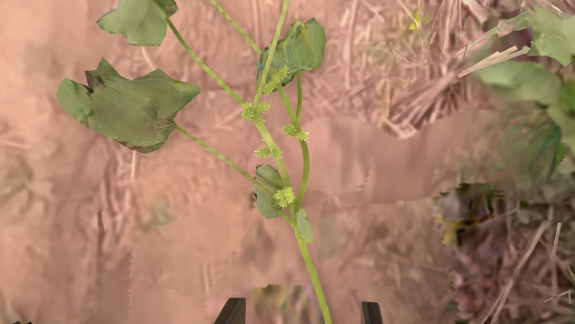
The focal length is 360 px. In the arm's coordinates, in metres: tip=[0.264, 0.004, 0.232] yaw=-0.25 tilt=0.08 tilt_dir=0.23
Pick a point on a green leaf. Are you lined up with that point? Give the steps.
Green leaf: pixel (113, 111)
Where the gripper would land: (306, 231)
Gap right in the image ~ -0.172 m
Gap up in the image ~ 0.095 m
Image right, in the arm's axes = (cos(yaw), sin(yaw)) = (cos(-0.25), sin(-0.25)) = (0.969, -0.247)
Image up, in the arm's axes = (-sin(yaw), cos(yaw)) = (0.247, 0.969)
Move = gap right * image right + gap up * image up = -0.172 * (0.969, -0.247) + 0.095 * (0.247, 0.969) = (-0.143, 0.135) m
New position = tip + move = (0.264, 0.004) + (-0.143, 0.135) = (0.121, 0.139) m
Length of the move = sqrt((-0.143)**2 + 0.135**2) = 0.197 m
Lined up (within 0.02 m)? 0.197 >= 0.02, so no
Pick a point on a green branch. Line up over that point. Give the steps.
Green branch: pixel (274, 187)
Where the gripper would land: (306, 231)
Gap right in the image ~ -0.032 m
Gap up in the image ~ 0.031 m
Image right, in the arm's axes = (cos(yaw), sin(yaw)) = (cos(-0.25), sin(-0.25)) = (0.969, -0.247)
Image up, in the arm's axes = (-sin(yaw), cos(yaw)) = (0.247, 0.969)
Move = gap right * image right + gap up * image up = -0.032 * (0.969, -0.247) + 0.031 * (0.247, 0.969) = (-0.023, 0.038) m
New position = tip + move = (0.264, 0.004) + (-0.023, 0.038) = (0.241, 0.042) m
Length of the move = sqrt((-0.023)**2 + 0.038**2) = 0.044 m
Already lined up (within 0.02 m)? 0.044 >= 0.02, so no
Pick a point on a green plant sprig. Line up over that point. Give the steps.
Green plant sprig: pixel (294, 132)
Where the gripper would land: (306, 231)
Gap right in the image ~ -0.013 m
Gap up in the image ~ 0.083 m
Image right, in the arm's axes = (cos(yaw), sin(yaw)) = (cos(-0.25), sin(-0.25)) = (0.969, -0.247)
Image up, in the arm's axes = (-sin(yaw), cos(yaw)) = (0.247, 0.969)
Move = gap right * image right + gap up * image up = -0.013 * (0.969, -0.247) + 0.083 * (0.247, 0.969) = (0.008, 0.084) m
New position = tip + move = (0.264, 0.004) + (0.008, 0.084) = (0.272, 0.088) m
Length of the move = sqrt(0.008**2 + 0.084**2) = 0.084 m
Already lined up (within 0.02 m)? 0.084 >= 0.02, so no
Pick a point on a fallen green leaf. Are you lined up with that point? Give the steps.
Fallen green leaf: pixel (562, 45)
Where the gripper would land: (306, 231)
Gap right in the image ~ 0.238 m
Gap up in the image ~ 0.178 m
Image right, in the arm's axes = (cos(yaw), sin(yaw)) = (cos(-0.25), sin(-0.25)) = (0.969, -0.247)
Image up, in the arm's axes = (-sin(yaw), cos(yaw)) = (0.247, 0.969)
Move = gap right * image right + gap up * image up = 0.238 * (0.969, -0.247) + 0.178 * (0.247, 0.969) = (0.275, 0.114) m
New position = tip + move = (0.264, 0.004) + (0.275, 0.114) = (0.539, 0.118) m
Length of the move = sqrt(0.275**2 + 0.114**2) = 0.298 m
Lined up (within 0.02 m)? 0.298 >= 0.02, so no
